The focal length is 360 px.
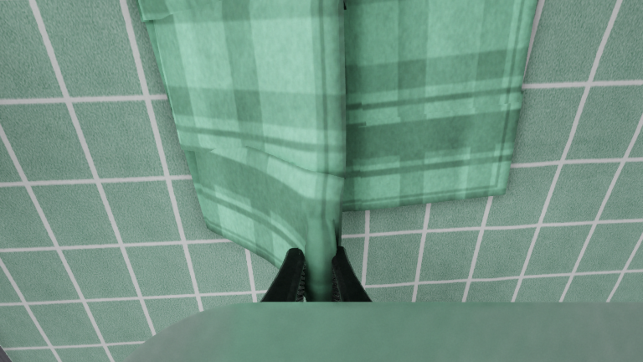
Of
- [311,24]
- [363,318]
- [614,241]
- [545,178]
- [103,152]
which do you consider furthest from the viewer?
[614,241]

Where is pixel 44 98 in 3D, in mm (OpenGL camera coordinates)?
(-138, 41, -180)

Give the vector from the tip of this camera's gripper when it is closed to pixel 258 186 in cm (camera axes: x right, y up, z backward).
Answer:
(-2.9, 3.1, -2.4)

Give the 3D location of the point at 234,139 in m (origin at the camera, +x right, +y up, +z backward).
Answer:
(-0.040, 0.019, -0.168)

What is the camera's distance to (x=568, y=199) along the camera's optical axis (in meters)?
0.230

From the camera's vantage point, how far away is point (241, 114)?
16.0 centimetres

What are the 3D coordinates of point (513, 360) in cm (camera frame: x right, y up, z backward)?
(1.0, -0.9, -1.9)

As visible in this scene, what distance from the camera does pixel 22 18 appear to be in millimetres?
163

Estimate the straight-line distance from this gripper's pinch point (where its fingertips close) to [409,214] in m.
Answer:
0.101

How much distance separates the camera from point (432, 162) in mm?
205

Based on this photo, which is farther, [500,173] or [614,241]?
[614,241]

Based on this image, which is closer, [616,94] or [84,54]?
[84,54]

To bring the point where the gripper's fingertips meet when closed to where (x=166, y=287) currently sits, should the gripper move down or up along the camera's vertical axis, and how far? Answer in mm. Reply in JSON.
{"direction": "down", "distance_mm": 39}

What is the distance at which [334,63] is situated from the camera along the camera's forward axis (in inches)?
5.20

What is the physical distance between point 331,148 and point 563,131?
0.149 metres

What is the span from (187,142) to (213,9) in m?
0.068

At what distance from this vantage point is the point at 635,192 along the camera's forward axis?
0.756 ft

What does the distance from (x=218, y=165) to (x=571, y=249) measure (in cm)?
24.3

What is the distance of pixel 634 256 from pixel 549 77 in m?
0.166

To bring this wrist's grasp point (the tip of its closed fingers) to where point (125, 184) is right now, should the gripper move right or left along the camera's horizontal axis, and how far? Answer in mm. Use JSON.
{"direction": "left", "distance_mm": 112}

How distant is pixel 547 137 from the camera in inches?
8.13

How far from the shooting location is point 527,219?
0.236m

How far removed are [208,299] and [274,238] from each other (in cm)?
11.1

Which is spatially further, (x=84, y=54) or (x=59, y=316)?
(x=59, y=316)

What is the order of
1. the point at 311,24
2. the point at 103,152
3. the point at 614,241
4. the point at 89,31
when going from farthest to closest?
1. the point at 614,241
2. the point at 103,152
3. the point at 89,31
4. the point at 311,24

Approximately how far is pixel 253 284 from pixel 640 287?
0.292 m

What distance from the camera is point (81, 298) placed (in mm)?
247
